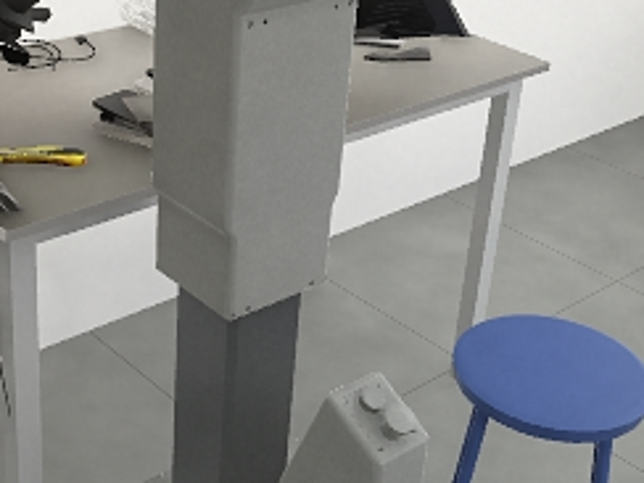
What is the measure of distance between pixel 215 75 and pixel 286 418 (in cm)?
53.7

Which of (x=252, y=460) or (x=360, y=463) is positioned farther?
(x=252, y=460)

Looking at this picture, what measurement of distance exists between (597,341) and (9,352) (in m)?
0.931

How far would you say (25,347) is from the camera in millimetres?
1667

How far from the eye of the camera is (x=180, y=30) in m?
1.312

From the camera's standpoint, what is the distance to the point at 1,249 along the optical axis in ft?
5.238

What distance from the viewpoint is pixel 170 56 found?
134.1 centimetres

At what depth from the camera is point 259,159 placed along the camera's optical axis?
1.343 metres

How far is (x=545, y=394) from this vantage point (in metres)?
1.801

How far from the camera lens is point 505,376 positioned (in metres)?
1.834

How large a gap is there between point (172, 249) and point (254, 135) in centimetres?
22.6

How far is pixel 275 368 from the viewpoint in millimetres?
1551

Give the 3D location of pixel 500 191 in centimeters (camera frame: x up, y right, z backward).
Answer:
(10.2, 35.8, -238.1)

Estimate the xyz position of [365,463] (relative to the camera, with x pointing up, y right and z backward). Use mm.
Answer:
(-251, 49, -1361)

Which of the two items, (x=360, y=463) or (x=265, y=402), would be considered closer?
(x=360, y=463)

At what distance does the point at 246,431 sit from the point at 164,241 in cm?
28.1

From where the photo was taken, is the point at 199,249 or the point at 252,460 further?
the point at 252,460
